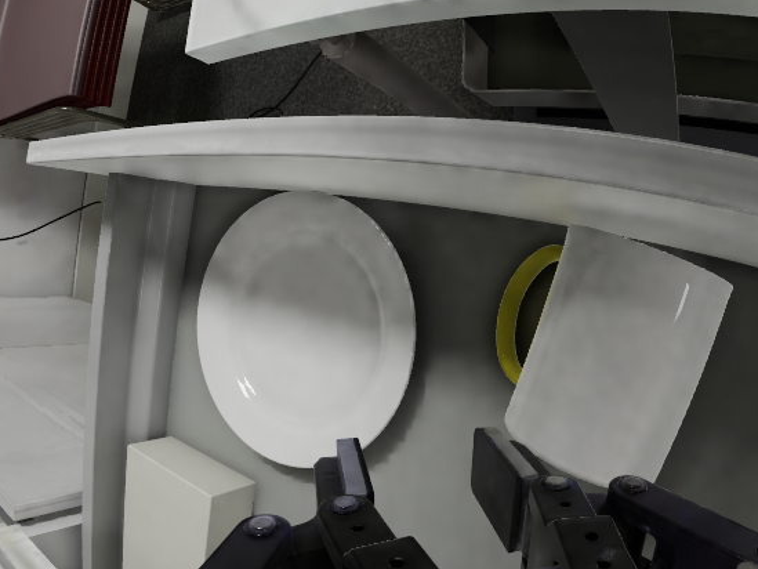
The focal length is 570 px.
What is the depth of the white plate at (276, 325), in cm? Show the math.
True size: about 18.5 cm
Edges: (306, 190), (306, 467)
Size in the image = 467 - 190 = 277 px
Distance from the camera = focal length * true size / size in the image = 570 * 18.5 / 277 = 38.1 cm
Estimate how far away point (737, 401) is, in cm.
22.5
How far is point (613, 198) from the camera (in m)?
0.168
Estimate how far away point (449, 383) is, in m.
0.331
